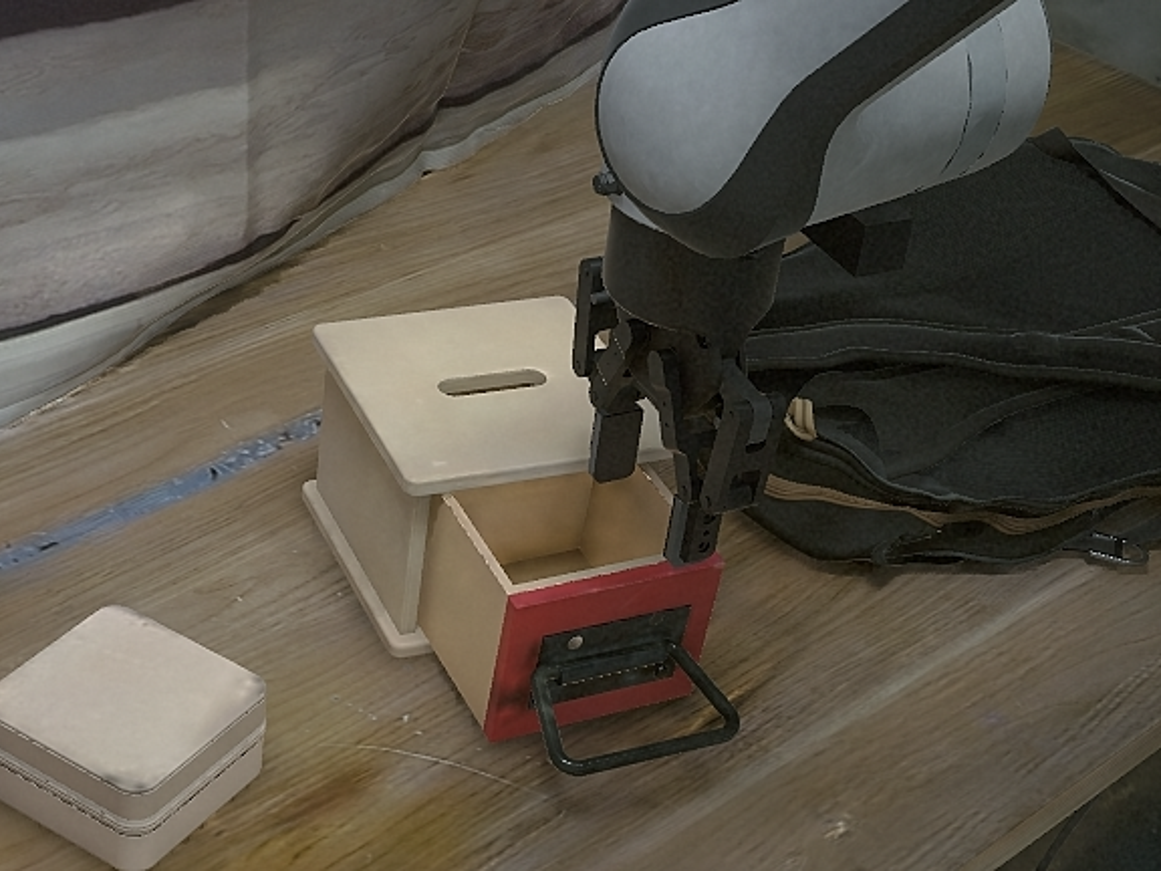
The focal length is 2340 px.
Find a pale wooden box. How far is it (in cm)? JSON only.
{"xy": [464, 388], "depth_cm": 121.9}
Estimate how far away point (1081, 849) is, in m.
2.199
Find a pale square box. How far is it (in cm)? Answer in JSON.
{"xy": [109, 757], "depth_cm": 103.7}
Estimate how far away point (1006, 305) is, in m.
1.457
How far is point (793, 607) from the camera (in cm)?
126.4
